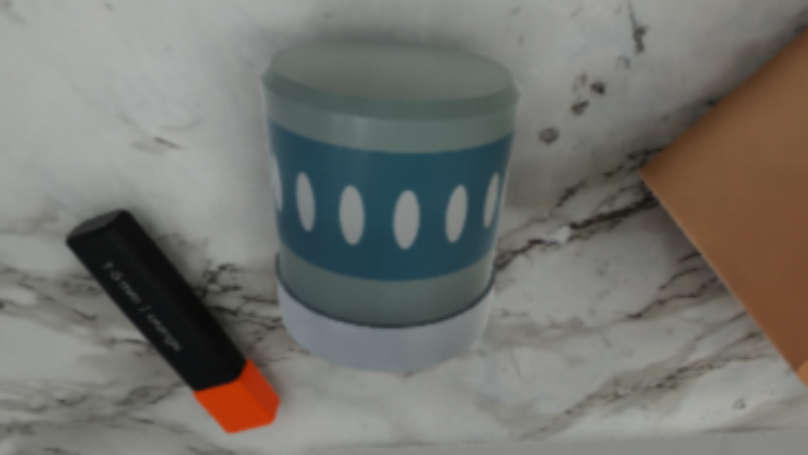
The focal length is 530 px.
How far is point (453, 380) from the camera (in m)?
0.233
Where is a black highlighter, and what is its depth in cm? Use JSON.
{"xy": [120, 236], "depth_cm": 17.1}
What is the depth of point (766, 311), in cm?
11.1
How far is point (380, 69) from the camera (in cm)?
11.9
